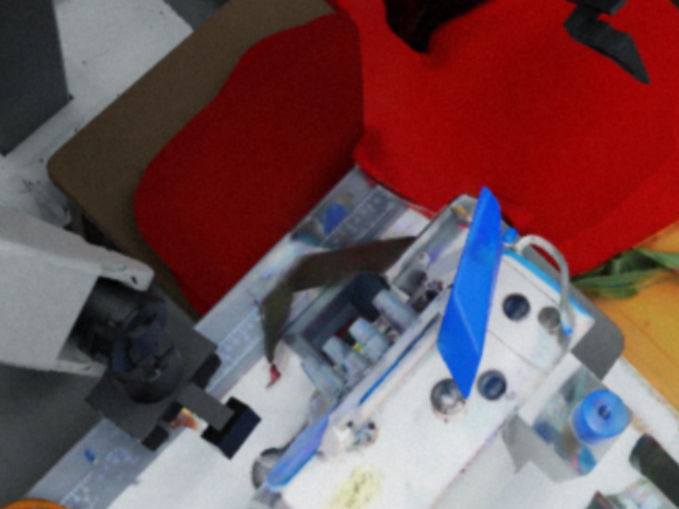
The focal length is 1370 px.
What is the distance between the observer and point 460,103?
1.378m

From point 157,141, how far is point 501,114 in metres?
0.437

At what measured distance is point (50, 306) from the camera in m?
1.022

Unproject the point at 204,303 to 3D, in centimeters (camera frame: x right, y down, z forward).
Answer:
(-14.8, 5.2, 152.9)

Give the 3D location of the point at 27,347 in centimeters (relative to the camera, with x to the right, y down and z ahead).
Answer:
(-22.7, 6.7, 102.7)

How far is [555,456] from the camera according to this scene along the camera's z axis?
1110mm

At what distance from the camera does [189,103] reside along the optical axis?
1618mm

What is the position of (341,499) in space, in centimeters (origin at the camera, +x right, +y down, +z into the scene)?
(0.2, 18.5, 106.2)

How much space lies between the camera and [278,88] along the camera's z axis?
5.130 ft

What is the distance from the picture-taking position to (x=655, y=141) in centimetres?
139.6

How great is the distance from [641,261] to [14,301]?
649mm

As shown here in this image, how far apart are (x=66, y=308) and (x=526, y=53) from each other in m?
0.592

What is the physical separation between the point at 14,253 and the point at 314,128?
62.1cm

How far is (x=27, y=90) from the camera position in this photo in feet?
5.633

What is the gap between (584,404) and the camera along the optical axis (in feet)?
3.536

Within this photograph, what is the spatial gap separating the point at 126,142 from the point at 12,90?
0.185 metres

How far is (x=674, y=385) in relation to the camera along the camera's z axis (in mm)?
1359

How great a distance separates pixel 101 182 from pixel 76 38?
39.3 cm
